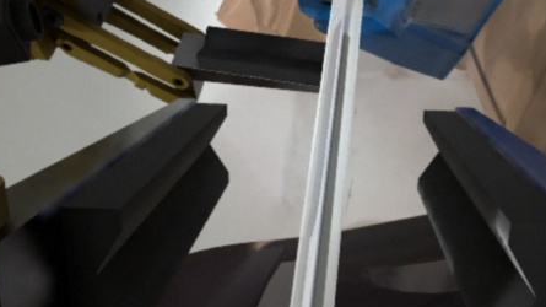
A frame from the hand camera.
Distance between the spot at pixel column 246, row 82 and the comb packet located at column 320, row 194 please 13.5 cm
Can you tell how far the comb packet located at column 320, row 194 is from the camera? 13.3 cm
How far is the spot at pixel column 153, row 210 from where the picture was taken? 9.4 cm
Please tell me the depth of the spot at pixel column 206, row 204 as seen from the camera. 11.4 cm
